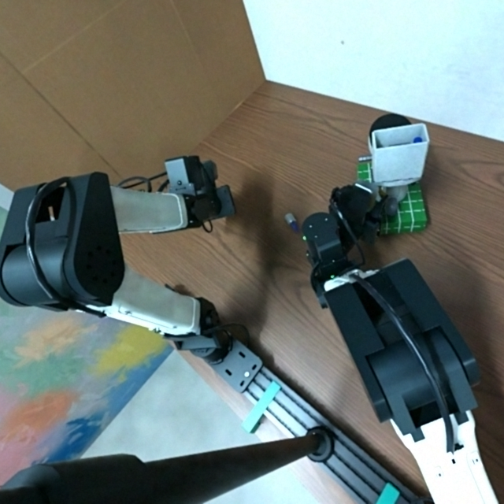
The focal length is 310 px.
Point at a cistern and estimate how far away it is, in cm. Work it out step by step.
Pixel: (406, 149)
Opposite edges: (396, 127), (402, 178)
Size in pixels = sqrt((402 - 396)^2 + (178 - 127)^2) = 51 px
Actual size ≈ 8.6 cm
Distance = focal length * actual size / size in pixels = 310 * 8.6 / 51 = 52.3 cm
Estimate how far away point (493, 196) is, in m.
0.678
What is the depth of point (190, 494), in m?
0.152
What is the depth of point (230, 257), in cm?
77.1
